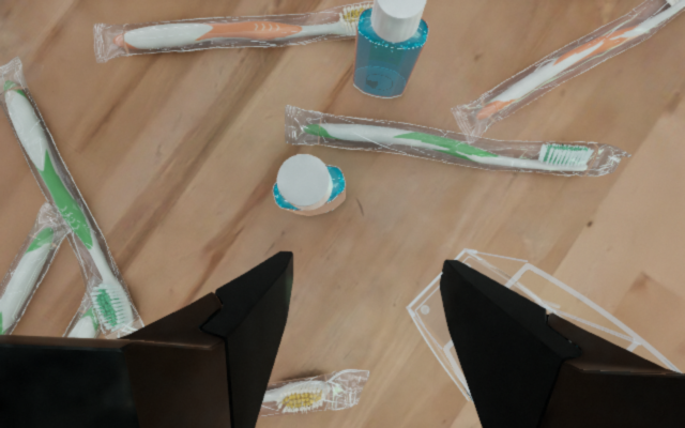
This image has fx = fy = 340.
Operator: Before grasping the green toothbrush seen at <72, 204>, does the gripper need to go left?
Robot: yep
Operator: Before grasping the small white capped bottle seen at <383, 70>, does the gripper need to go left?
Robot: nope
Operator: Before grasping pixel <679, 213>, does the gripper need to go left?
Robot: nope
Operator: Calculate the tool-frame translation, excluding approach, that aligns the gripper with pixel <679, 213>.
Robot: right by 215 millimeters, down by 26 millimeters
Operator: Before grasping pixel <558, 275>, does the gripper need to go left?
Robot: nope
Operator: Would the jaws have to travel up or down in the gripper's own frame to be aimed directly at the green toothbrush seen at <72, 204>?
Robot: down
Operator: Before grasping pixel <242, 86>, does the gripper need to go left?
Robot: yep
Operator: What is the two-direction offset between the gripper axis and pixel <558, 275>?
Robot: right by 133 millimeters, down by 64 millimeters
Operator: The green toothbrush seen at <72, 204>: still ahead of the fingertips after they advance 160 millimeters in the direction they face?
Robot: nope
